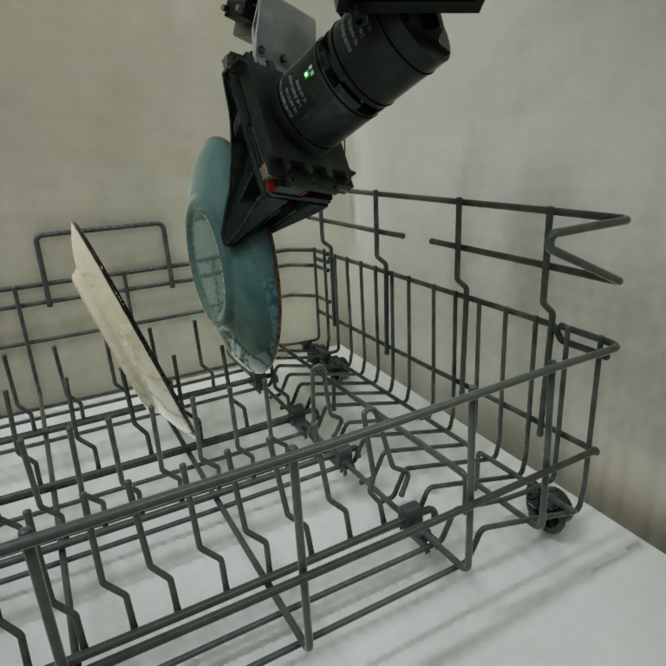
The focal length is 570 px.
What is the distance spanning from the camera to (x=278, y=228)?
1.412ft

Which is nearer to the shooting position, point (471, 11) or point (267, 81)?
point (471, 11)

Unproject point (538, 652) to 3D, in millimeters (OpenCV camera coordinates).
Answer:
(124, 194, 343)

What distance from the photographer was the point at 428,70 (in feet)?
1.070

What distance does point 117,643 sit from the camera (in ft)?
0.995

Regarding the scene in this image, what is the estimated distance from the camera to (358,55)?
0.320 metres

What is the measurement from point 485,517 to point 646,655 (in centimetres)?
14.5

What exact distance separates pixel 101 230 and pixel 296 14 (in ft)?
1.058

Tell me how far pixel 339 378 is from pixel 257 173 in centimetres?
36.5

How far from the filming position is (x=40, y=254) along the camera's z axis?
1.916 ft

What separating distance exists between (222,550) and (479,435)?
284mm

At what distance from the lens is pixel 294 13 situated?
404mm

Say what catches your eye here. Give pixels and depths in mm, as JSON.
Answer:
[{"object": "teal plate", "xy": [224, 272], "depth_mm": 457}, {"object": "cream plate", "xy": [120, 338], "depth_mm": 421}, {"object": "grey wire dish rack", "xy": [554, 516], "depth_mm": 391}]

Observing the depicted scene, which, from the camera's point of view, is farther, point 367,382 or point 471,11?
point 367,382

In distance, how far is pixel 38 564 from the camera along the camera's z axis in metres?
0.212

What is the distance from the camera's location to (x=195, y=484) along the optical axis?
23.1 cm

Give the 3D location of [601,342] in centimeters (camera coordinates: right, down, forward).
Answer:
(17.3, 0.6, 36.5)

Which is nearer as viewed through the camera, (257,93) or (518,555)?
(257,93)
